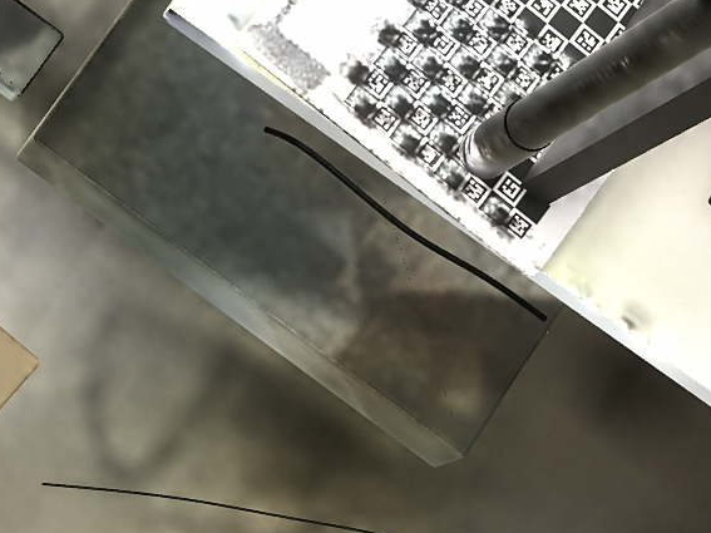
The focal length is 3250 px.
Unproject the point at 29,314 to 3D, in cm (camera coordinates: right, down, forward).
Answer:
(-30.4, 4.4, 302.7)

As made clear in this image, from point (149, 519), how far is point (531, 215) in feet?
2.53

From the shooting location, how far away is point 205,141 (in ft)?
9.87

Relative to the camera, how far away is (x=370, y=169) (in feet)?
10.00

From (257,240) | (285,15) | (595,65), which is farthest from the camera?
(257,240)

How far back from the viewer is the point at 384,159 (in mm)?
2356

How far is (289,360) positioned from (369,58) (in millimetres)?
764

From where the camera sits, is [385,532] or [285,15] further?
[385,532]

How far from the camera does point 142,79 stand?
9.844 feet

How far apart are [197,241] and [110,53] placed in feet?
0.63

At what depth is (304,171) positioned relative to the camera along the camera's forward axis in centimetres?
303.0

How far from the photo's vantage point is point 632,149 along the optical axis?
220.2 centimetres

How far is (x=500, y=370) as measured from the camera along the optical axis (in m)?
3.05

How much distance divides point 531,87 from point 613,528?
858mm

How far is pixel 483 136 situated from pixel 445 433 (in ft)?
2.46

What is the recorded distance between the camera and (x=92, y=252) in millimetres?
3054

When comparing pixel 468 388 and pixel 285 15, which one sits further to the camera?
pixel 468 388

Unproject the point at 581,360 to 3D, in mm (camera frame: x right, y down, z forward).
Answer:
(221, 92, 3175)

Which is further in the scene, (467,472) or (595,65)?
(467,472)

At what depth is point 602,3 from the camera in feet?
7.96

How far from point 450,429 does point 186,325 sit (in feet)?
0.89

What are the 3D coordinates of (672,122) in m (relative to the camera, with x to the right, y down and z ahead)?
(0.207, -0.094, 2.124)

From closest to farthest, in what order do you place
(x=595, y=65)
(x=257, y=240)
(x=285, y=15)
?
(x=595, y=65) → (x=285, y=15) → (x=257, y=240)
